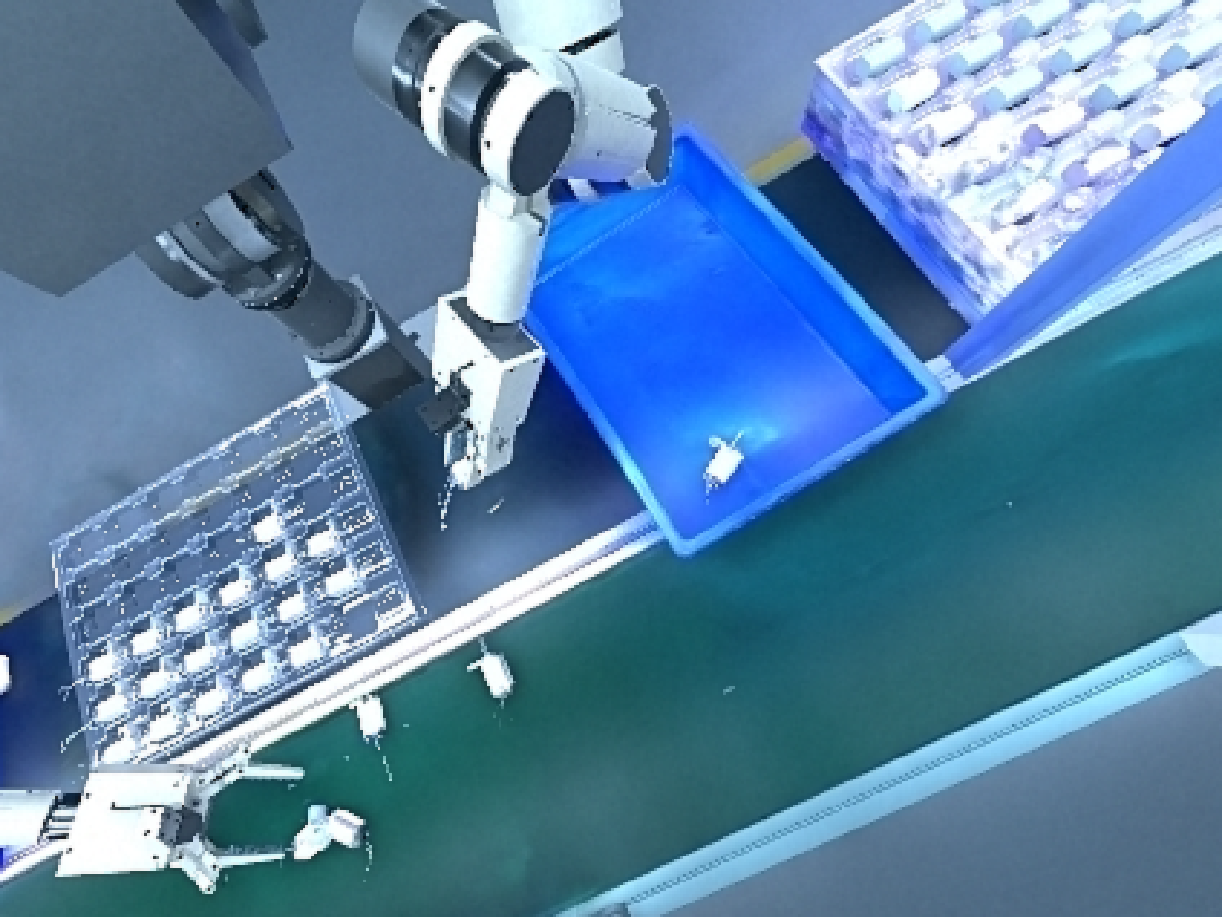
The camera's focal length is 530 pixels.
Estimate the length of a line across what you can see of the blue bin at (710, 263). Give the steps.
Actual size ≈ 30.1 cm
Opposite edges: (585, 412), (822, 256)
Apparent size = √((822 - 585)² + (412 - 256)²) = 284 px
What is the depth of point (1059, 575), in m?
0.527
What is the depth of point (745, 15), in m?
1.639
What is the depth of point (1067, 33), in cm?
56.4
